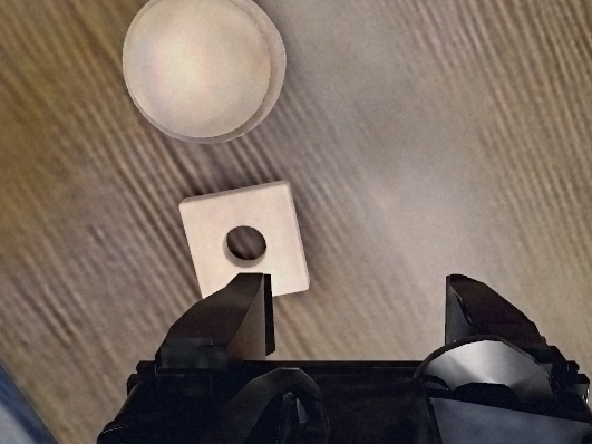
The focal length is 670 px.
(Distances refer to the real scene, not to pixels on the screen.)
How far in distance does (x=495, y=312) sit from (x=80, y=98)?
18.0 cm

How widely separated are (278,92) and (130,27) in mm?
46

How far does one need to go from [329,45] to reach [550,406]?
0.162 meters

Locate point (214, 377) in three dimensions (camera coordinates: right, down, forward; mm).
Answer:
(-17, 32, 140)

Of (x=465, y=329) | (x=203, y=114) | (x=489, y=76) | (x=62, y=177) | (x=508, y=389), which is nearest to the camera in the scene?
(x=508, y=389)

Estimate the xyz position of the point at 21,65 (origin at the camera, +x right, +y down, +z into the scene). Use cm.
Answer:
(-10.3, -5.9, 25.8)

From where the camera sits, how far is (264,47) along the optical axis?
0.193 meters

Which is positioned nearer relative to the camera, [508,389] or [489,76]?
[508,389]

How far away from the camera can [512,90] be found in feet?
0.818

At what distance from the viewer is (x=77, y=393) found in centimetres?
29.5

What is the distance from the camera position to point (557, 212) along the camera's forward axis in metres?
0.261

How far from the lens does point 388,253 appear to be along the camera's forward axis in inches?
10.61

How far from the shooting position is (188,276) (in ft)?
0.909

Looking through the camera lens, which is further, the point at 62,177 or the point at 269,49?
the point at 62,177

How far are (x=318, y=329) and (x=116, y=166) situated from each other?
10.5cm

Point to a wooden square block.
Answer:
[291, 273]

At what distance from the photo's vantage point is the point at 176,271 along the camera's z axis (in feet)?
0.909

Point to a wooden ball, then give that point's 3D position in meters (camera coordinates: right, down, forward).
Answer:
(199, 80), at (-0.026, -0.038, 0.180)

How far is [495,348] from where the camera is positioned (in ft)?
0.421
